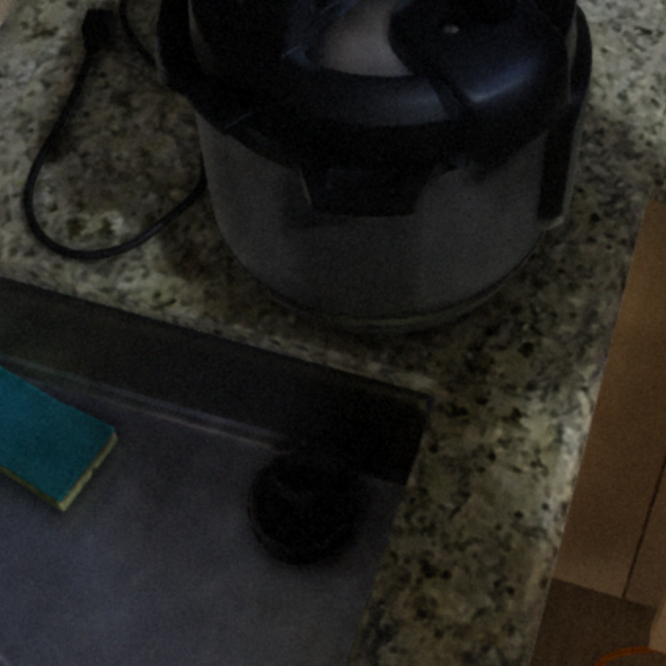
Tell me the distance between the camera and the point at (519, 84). 0.696 m
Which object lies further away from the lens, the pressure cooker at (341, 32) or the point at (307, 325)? the point at (307, 325)
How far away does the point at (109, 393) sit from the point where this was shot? 1.060 m
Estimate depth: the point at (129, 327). 0.980 m
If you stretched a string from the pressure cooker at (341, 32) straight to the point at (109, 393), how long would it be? 0.439 m
